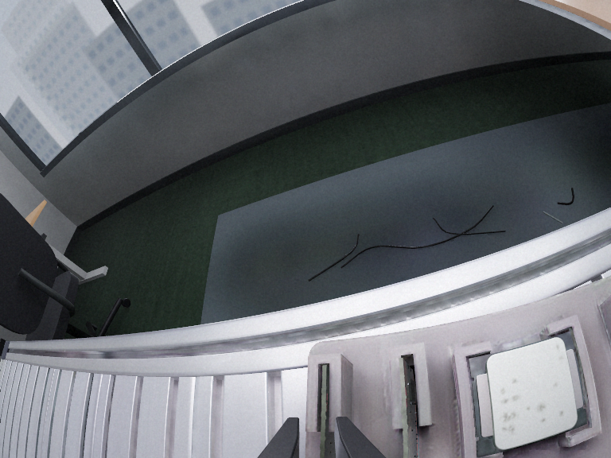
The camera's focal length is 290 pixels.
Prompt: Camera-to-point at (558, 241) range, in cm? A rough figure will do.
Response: 13 centimeters.

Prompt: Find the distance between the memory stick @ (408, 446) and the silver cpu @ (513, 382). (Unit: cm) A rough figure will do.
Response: 5 centimeters.

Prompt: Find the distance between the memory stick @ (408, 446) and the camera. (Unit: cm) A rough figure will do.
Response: 8 centimeters.

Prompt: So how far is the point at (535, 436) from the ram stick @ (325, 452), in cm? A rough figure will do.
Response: 9 centimeters.

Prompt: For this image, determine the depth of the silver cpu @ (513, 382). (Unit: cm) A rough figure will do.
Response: 9 centimeters.

